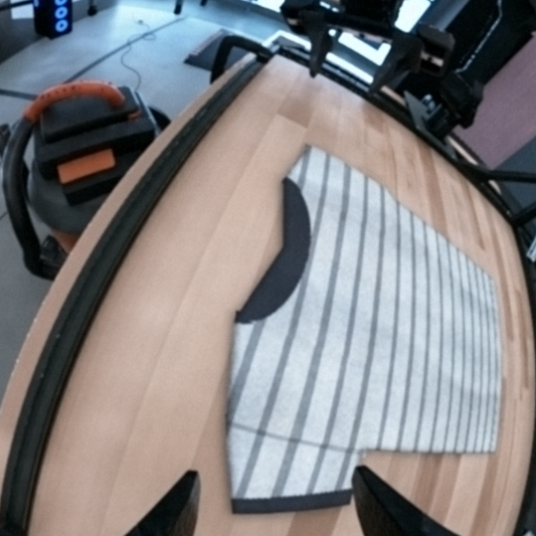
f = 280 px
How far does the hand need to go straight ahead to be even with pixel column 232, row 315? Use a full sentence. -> Measured along the approach axis, the fingertips are short of pixel column 232, row 315 by 4.9 inches.
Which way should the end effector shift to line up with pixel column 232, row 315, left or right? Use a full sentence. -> Horizontally, pixel column 232, row 315 is offset from the gripper to the left.
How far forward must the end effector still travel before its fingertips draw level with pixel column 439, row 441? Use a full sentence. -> Measured along the approach axis, the fingertips are short of pixel column 439, row 441 by 4.4 inches.
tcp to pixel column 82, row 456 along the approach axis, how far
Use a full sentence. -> Moving straight along its axis, the tool tip reaches the level of pixel column 82, row 456 after 1.5 inches.
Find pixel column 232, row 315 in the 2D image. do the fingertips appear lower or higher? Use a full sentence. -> In the 2D image, the fingertips appear lower than pixel column 232, row 315.
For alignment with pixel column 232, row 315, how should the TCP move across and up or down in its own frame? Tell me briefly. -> Go 1.0 inches left and 1.1 inches up.
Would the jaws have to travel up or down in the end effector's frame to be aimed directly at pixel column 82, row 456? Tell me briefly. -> Go down.
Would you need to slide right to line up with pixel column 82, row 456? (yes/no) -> no
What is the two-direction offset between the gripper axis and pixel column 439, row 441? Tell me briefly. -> Move 7.3 inches right and 4.5 inches down.
